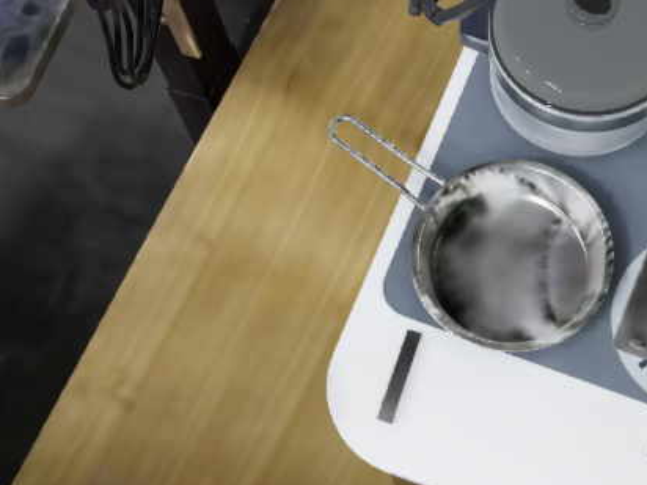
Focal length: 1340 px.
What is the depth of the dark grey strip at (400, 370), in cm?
81.8
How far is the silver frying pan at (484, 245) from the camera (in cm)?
85.0
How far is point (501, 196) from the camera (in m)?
0.843
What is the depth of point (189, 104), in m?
1.551
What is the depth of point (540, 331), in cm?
81.4
